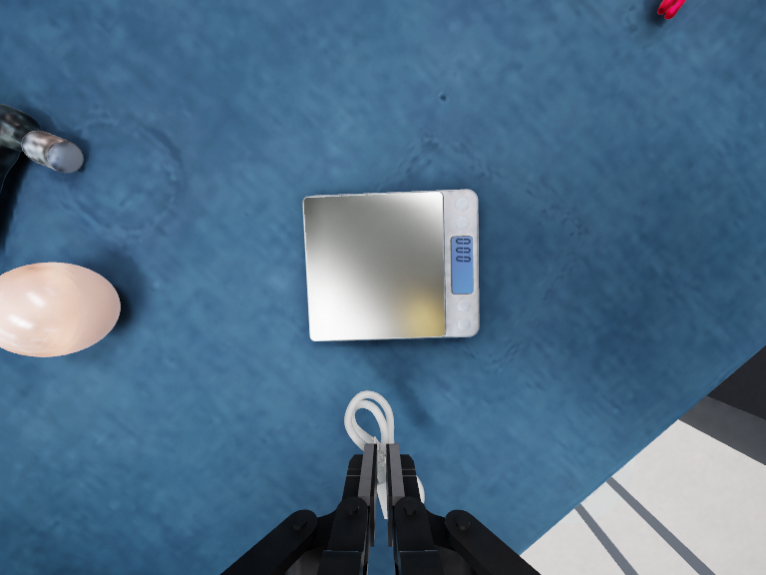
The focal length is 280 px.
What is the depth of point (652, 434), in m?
0.22
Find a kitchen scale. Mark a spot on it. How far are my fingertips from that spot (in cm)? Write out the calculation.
Where the fingertips would meet: at (381, 468), depth ~ 14.4 cm
Kitchen scale: at (407, 287), depth ~ 19.3 cm
Ahead = object depth - fingertip depth = 19.3 - 14.4 = 4.9 cm
Right of the fingertips ~ 1.7 cm
Down from the fingertips ~ -9.4 cm
Distance = sqrt(ahead**2 + right**2 + down**2) = sqrt(4.9**2 + 1.7**2 + (-9.4)**2) = 10.7 cm
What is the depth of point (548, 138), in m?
0.20
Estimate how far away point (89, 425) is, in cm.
22.5
